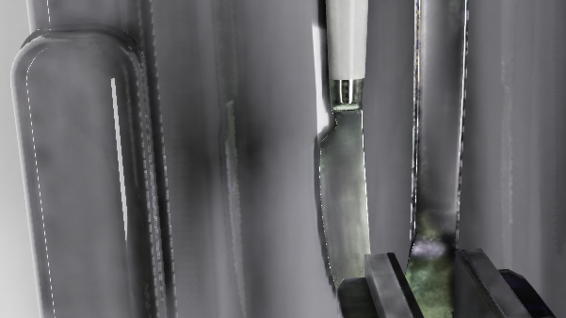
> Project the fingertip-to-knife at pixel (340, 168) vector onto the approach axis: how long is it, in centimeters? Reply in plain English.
Measured along the approach axis, the fingertips are short of the knife at pixel (340, 168) by 9.0 centimetres.
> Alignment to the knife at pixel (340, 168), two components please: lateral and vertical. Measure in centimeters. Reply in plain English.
Aiming the tool tip at the knife at pixel (340, 168) without moving forward requires 1.0 centimetres to the left and 0.5 centimetres up.
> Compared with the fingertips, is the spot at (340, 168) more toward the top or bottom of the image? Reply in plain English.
The spot at (340, 168) is closer to the top edge than the fingertips.
